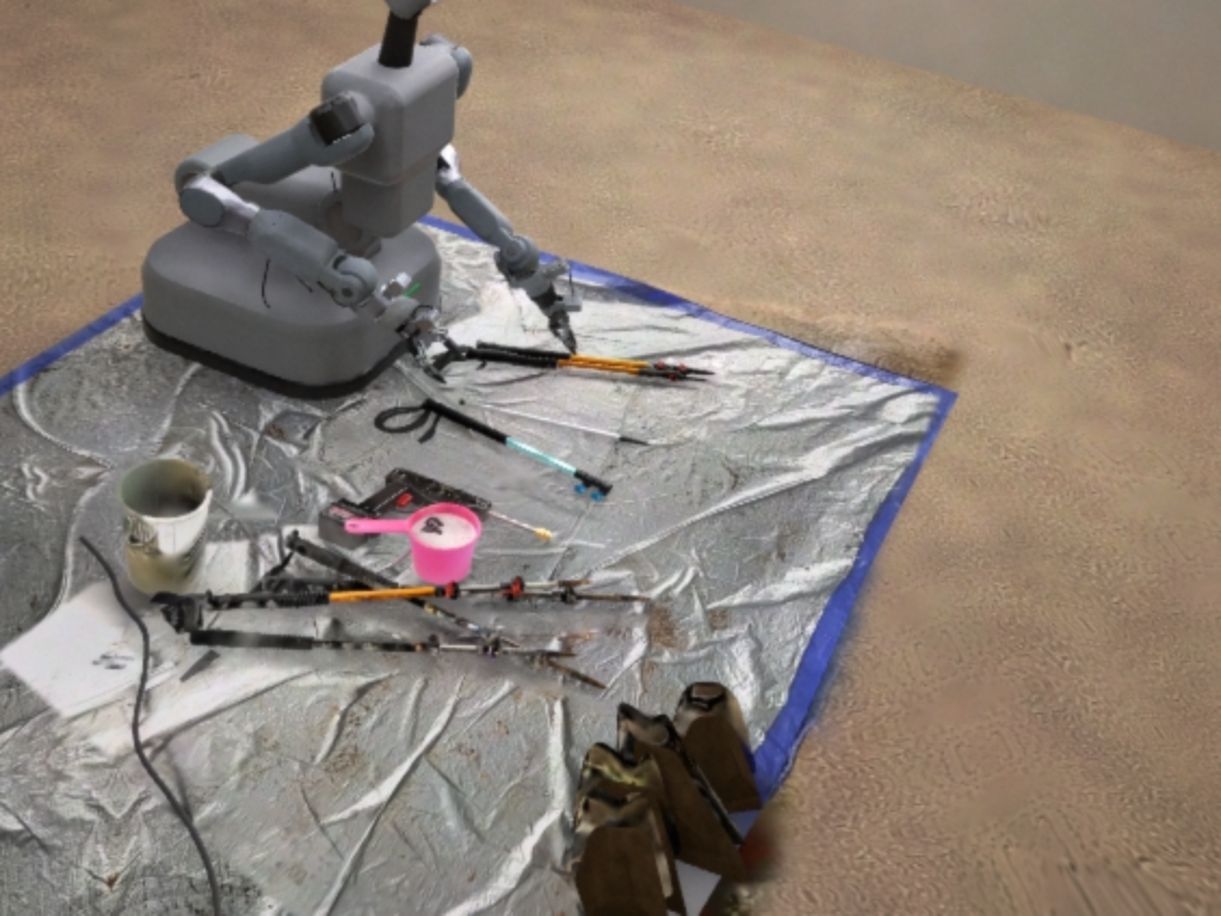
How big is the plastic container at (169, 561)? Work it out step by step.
True size ≈ 25.4 cm
Edges: (163, 459), (163, 590)
Size in the image = 590 − 459 = 131 px
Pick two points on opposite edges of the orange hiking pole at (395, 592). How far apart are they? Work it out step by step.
True size ≈ 83.2 cm
Edges: (149, 603), (581, 585)
Size in the image = √((581 − 149)² + (603 − 585)²) = 432 px
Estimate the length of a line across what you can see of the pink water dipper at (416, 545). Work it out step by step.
True size ≈ 13.2 cm
Edges: (411, 515), (423, 579)
Size in the image = √((423 − 411)² + (579 − 515)²) = 65 px
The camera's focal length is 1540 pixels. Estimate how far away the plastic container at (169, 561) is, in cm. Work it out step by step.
Depth = focal length × true size / size in the image = 1540 × 25.4 / 131 = 298.6 cm
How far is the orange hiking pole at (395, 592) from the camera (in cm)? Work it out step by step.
Depth = focal length × true size / size in the image = 1540 × 83.2 / 432 = 296.6 cm
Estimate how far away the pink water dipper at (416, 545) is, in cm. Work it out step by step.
Depth = focal length × true size / size in the image = 1540 × 13.2 / 65 = 312.7 cm
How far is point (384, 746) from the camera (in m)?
2.78
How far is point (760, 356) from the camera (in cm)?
402.2
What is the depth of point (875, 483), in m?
3.62
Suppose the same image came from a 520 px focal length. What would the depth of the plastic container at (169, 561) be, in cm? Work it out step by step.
Depth = focal length × true size / size in the image = 520 × 25.4 / 131 = 100.8 cm
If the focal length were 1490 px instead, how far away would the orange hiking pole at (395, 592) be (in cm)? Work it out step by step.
Depth = focal length × true size / size in the image = 1490 × 83.2 / 432 = 287.0 cm
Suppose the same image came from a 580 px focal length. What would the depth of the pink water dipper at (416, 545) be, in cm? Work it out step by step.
Depth = focal length × true size / size in the image = 580 × 13.2 / 65 = 117.8 cm
